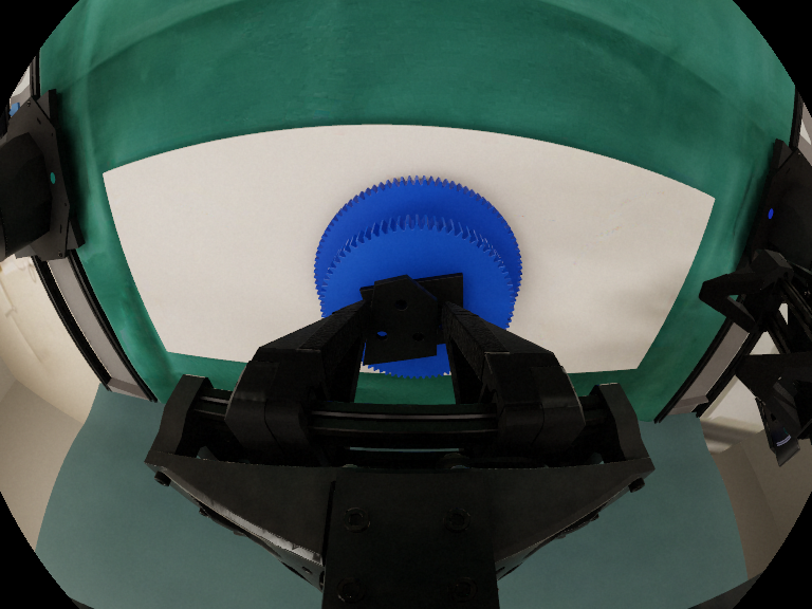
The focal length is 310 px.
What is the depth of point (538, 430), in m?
0.07
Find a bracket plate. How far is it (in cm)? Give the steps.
Pixel: (379, 350)
Endpoints: (369, 319), (437, 319)
Size in pixels = 437 - 369 = 68 px
Actual size ~ 3.4 cm
Depth = focal length * actual size / size in pixels = 310 * 3.4 / 68 = 15.5 cm
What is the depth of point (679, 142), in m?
0.16
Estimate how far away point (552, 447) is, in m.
0.08
